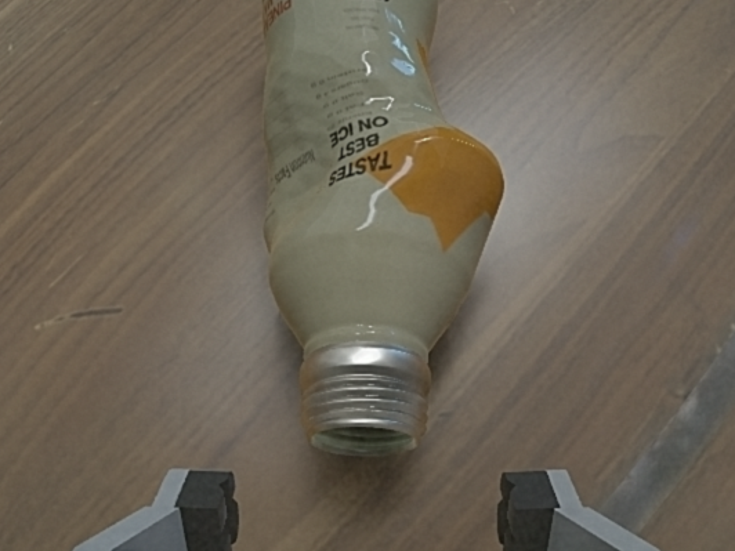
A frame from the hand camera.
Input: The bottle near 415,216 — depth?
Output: The bottle near 415,216 sits about 19 cm away.
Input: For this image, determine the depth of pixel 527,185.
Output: Pixel 527,185 sits about 27 cm away.
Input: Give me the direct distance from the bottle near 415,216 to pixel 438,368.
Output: About 7 cm apart.
